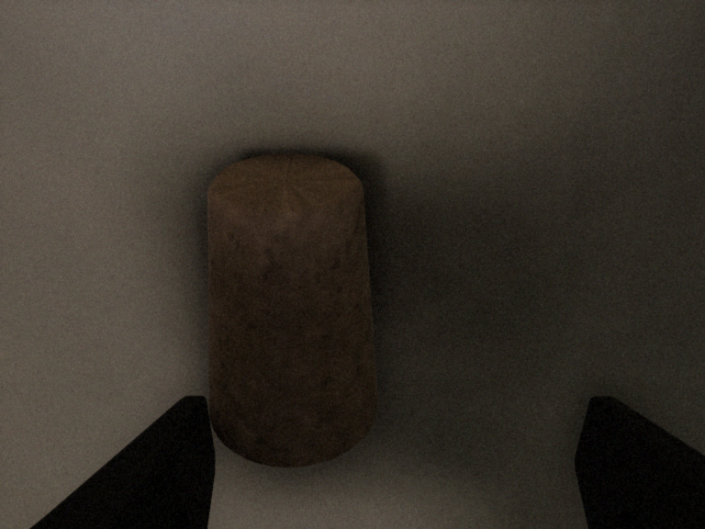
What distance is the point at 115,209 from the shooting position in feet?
0.26

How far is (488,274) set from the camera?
0.09 m

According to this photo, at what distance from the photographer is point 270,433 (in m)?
0.07

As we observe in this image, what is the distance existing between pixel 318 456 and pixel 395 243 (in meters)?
0.03

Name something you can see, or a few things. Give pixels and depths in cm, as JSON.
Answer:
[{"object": "cork stopper", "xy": [286, 316], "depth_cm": 6.5}]

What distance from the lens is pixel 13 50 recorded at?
66mm

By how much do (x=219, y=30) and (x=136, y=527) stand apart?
2.01 inches

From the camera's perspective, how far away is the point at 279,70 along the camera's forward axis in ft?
0.22

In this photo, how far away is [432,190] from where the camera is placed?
0.08 metres

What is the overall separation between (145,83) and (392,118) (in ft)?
0.09

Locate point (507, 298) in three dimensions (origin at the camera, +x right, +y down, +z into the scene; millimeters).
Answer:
(22, 5, 88)

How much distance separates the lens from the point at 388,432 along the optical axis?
106 mm

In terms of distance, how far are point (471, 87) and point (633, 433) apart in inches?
1.77

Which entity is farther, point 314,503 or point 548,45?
point 314,503

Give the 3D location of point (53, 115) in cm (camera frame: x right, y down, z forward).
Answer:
(-3.4, -1.7, 7.0)

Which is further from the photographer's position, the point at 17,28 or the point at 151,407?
the point at 151,407

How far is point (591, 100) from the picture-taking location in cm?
7.0

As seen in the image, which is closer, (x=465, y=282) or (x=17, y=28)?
(x=17, y=28)
